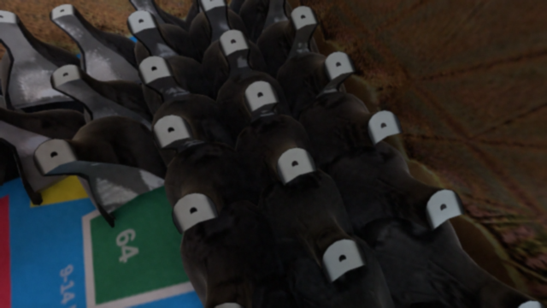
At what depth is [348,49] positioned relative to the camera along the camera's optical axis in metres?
0.127

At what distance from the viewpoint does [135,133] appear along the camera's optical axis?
11.9 centimetres

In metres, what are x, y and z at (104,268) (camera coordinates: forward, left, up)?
(0.116, 0.101, -0.068)

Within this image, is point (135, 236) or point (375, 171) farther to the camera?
point (135, 236)

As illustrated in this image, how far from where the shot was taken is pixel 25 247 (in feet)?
0.395

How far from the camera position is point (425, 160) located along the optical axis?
107 mm

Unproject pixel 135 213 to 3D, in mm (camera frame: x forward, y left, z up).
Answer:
(127, 91, -39)

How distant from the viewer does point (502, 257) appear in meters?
0.090

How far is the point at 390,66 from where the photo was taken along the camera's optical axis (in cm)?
10.3

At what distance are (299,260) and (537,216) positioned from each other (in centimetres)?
9.3

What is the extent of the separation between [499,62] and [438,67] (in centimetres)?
1.9

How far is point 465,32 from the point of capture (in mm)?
69

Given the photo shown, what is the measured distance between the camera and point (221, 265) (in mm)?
78

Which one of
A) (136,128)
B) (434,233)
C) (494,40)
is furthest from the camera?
(136,128)

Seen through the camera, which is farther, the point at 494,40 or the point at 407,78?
the point at 407,78

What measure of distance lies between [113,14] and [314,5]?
17.0 cm

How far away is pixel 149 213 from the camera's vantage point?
4.98 inches

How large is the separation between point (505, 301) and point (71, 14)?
259 millimetres

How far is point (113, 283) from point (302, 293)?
111 millimetres

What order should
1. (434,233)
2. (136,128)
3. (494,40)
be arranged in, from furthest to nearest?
(136,128) → (434,233) → (494,40)

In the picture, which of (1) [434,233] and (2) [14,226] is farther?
(2) [14,226]

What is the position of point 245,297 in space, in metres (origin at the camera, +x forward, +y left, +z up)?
(0.068, 0.010, -0.051)

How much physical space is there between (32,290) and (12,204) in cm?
6.0
